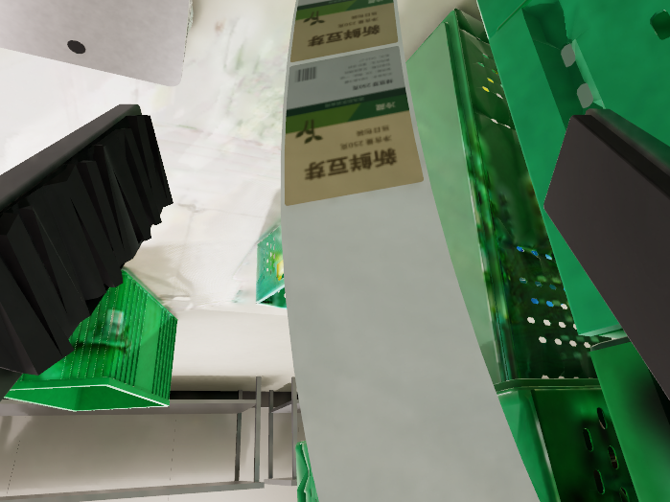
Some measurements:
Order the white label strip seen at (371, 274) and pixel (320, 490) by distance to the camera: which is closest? Should be pixel (320, 490).
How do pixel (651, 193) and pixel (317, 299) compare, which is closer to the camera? Pixel (651, 193) is in front.
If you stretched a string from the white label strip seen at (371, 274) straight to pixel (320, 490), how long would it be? Close to 68 mm.
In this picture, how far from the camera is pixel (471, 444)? I'd estimate 120 mm.
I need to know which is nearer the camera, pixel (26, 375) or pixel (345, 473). That's pixel (345, 473).
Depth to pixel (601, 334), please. The depth is 205 mm.
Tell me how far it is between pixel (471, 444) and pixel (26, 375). About 1663 mm.
